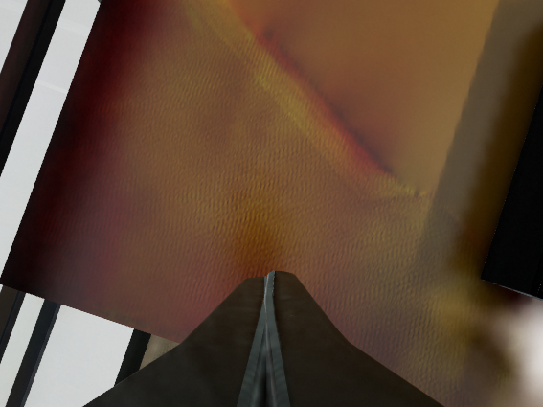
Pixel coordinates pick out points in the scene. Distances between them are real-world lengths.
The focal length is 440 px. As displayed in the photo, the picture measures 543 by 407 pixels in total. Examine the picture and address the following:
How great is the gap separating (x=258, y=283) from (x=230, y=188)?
0.932 ft

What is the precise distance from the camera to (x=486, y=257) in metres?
0.36

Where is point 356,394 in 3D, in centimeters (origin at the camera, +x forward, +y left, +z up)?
(3.6, -0.7, -1.5)

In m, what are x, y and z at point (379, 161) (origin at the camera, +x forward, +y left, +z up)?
(0.361, -0.089, 0.035)

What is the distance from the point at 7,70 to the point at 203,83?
0.26m

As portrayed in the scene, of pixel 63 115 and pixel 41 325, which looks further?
pixel 41 325

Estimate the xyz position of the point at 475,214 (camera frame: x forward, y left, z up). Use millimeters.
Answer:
(363, -168, -9)

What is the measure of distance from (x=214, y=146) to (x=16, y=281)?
189 mm

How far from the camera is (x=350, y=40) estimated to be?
1.186ft

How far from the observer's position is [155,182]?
1.163 feet

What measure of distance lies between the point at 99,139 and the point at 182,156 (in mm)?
68

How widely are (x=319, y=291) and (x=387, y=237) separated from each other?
0.234 ft

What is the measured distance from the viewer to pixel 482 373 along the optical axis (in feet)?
1.19

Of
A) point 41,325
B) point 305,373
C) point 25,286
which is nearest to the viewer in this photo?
point 305,373

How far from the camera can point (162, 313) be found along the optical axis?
35.3cm

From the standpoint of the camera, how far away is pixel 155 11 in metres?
0.36

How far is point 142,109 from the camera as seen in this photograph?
35.5 cm

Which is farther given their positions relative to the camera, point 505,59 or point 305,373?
point 505,59

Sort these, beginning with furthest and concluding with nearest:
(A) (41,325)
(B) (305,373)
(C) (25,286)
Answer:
(A) (41,325) → (C) (25,286) → (B) (305,373)

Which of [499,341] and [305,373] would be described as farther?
[499,341]

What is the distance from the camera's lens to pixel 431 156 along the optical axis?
36.2 cm

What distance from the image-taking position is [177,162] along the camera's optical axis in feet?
1.17

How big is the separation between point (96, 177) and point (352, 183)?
0.680 feet
